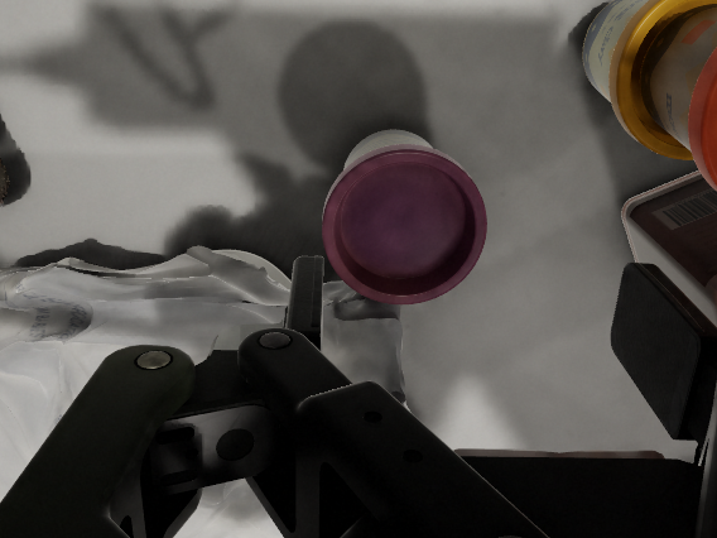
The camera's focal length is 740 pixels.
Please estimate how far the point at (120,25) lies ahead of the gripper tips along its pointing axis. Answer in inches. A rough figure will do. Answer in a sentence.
Along where the gripper points, the separation between its tips and the point at (120,25) is 4 in.
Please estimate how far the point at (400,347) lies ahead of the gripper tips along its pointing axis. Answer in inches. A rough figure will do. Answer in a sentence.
Along where the gripper points, the separation between its tips and the point at (400,347) is 2 in.
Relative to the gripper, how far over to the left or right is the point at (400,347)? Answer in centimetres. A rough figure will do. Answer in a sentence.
Measured sideways from the fingers, the position of the point at (400,347) is 1 cm to the left.
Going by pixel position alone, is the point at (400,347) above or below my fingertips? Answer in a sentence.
In the photo, the point at (400,347) is below the fingertips.
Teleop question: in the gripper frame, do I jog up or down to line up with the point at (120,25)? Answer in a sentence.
In the end effector's frame, pointing straight at the point at (120,25) requires the gripper to move up.
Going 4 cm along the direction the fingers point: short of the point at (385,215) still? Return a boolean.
True
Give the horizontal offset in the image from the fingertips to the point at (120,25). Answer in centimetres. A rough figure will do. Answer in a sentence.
Laterally, the point at (120,25) lies away from the gripper tips by 10 cm to the left.
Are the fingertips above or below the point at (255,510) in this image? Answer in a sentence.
The fingertips appear above the point at (255,510) in the image.
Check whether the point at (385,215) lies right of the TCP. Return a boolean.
False
